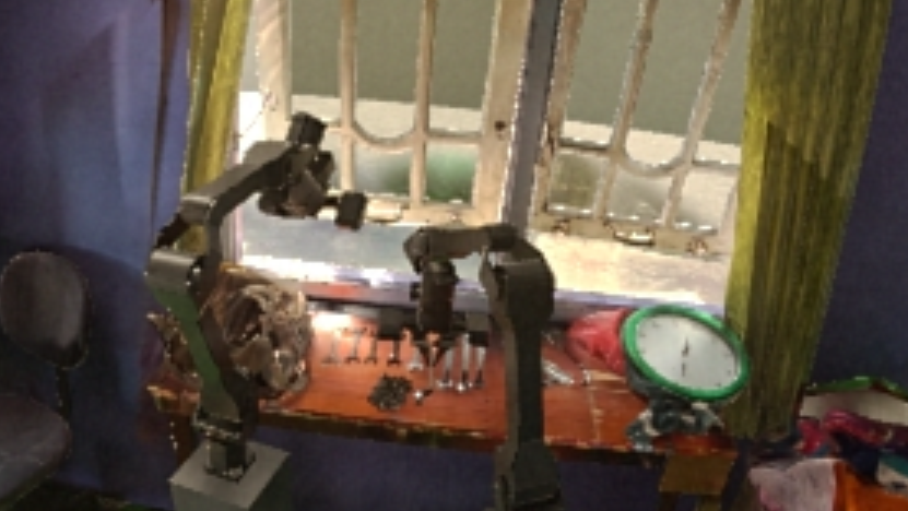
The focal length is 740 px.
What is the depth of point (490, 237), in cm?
93.5
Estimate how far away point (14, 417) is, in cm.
150.1
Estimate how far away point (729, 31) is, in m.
1.373
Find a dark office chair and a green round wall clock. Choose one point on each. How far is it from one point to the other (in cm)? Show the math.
Dark office chair: pixel (27, 437), depth: about 144.8 cm
Green round wall clock: pixel (657, 335), depth: about 147.7 cm
Gap across the image: about 142.5 cm
Depth gap = 147.7 - 144.8 = 2.9 cm
Distance = sqrt(gap across the image^2 + depth gap^2) = sqrt(142.5^2 + 2.9^2) = 142.5 cm
